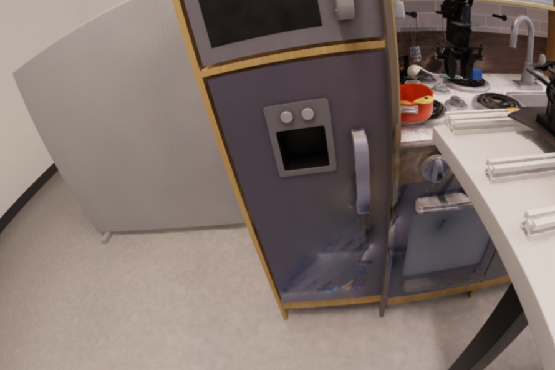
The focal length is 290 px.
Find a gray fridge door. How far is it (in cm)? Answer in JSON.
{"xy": [296, 150], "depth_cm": 56.7}
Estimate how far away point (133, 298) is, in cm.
105.6
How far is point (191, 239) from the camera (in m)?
1.294
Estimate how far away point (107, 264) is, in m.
1.255
